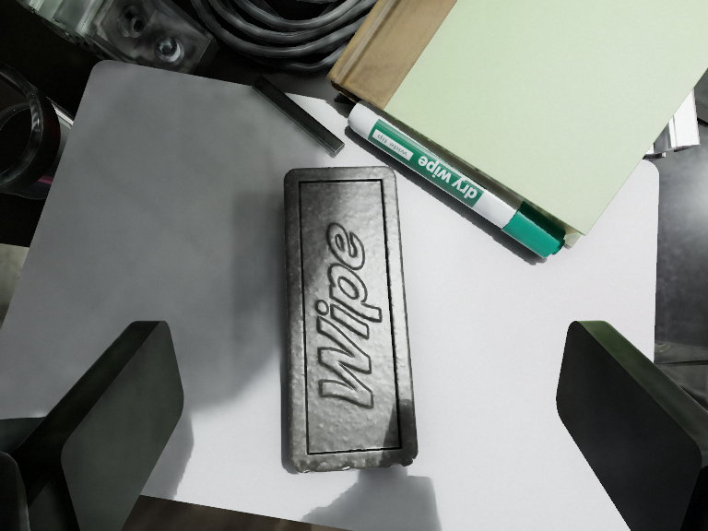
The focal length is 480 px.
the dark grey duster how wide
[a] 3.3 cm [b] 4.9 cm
[b] 4.9 cm
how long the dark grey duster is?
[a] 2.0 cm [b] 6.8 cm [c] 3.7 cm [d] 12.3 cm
[d] 12.3 cm
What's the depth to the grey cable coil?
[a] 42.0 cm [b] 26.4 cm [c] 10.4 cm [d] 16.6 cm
[b] 26.4 cm
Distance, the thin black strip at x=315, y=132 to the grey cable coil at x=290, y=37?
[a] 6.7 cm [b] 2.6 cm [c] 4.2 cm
[a] 6.7 cm
